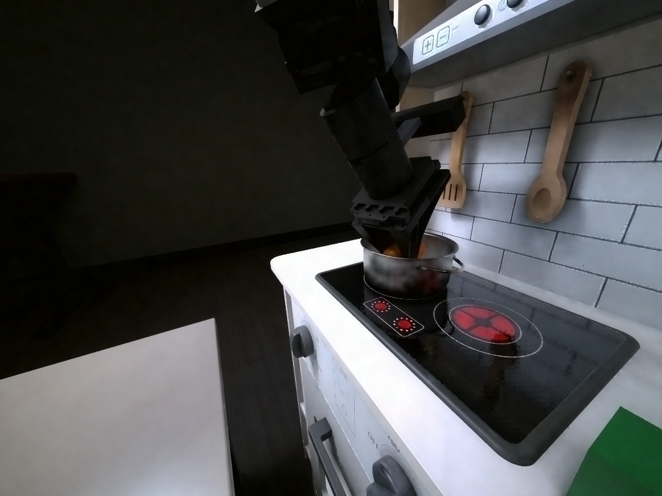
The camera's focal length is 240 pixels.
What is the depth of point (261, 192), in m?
2.09
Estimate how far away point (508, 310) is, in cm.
25.3
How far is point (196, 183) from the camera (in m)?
1.85
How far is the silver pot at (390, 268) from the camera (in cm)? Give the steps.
Actual size: about 11.2 cm
Edge pixels: (364, 268), (459, 260)
Apparent size = sqrt((459 - 364)^2 + (268 - 260)^2) = 95 px
Depth = focal length * actual size / apparent size = 240 * 11.2 / 95 = 28.3 cm
